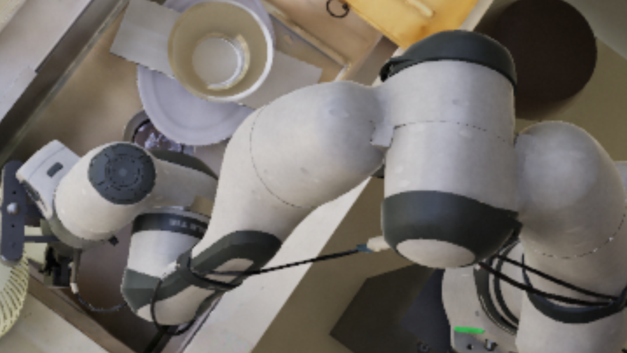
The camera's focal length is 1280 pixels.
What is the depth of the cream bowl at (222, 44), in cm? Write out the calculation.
Actual span ≈ 15.1 cm
Edges: (168, 50), (272, 50)
Span in the image = 272 − 168 = 104 px
Depth = focal length × actual span / span in the image = 1280 × 15.1 / 104 = 185.8 cm
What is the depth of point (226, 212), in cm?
124.5
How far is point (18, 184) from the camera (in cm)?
149.8
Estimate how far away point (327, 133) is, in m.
1.12
